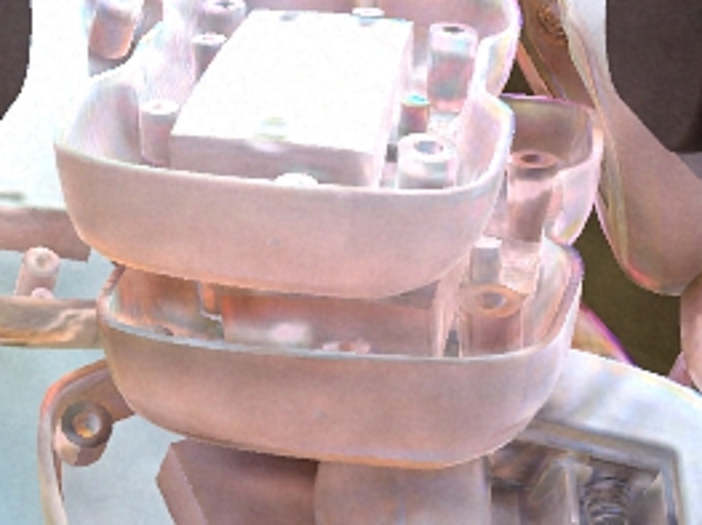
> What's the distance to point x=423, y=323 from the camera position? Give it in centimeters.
15.3
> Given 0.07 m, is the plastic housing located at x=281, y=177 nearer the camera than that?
no
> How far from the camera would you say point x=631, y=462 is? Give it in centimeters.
16.5
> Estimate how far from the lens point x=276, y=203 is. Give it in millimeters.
144
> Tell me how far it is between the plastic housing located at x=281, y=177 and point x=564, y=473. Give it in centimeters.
5.1
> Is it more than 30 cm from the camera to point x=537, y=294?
no
